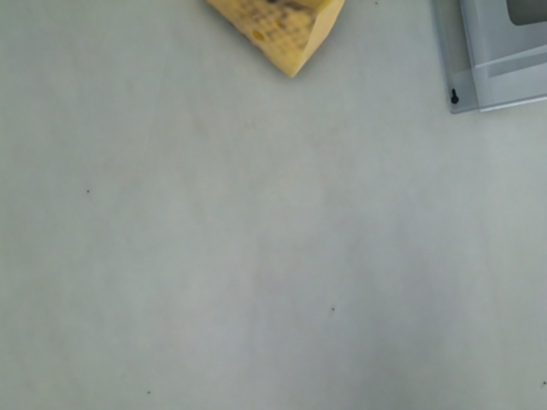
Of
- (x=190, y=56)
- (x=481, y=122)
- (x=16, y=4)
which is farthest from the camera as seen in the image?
(x=481, y=122)

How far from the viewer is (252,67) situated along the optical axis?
8.56 inches

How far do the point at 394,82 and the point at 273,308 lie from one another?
13.3 centimetres

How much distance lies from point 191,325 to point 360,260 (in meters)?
0.09

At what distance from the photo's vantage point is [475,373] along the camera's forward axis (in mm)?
279

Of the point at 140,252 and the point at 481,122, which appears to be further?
the point at 481,122

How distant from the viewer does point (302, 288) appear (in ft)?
0.76

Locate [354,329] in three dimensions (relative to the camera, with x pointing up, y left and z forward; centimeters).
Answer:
(-6.4, -4.1, 24.4)

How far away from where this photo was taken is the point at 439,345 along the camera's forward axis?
0.27 meters

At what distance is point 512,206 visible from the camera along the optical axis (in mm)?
289

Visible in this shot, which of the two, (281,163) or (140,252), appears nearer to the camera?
(140,252)

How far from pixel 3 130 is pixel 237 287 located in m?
0.11

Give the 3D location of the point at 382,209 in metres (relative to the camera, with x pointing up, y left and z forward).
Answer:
(-0.002, -0.057, 0.249)

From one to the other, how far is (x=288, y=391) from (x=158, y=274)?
0.284 ft

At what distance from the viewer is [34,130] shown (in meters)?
0.18

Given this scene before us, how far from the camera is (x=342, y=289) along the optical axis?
240mm

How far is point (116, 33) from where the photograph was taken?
0.19 metres

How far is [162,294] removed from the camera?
0.666 ft

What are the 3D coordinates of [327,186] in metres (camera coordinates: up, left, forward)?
(0.009, -0.027, 0.235)

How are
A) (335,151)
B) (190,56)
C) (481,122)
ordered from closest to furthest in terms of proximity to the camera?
(190,56) < (335,151) < (481,122)

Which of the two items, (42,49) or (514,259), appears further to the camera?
(514,259)

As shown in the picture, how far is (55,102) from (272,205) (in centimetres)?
10.1

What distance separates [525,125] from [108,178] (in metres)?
0.25
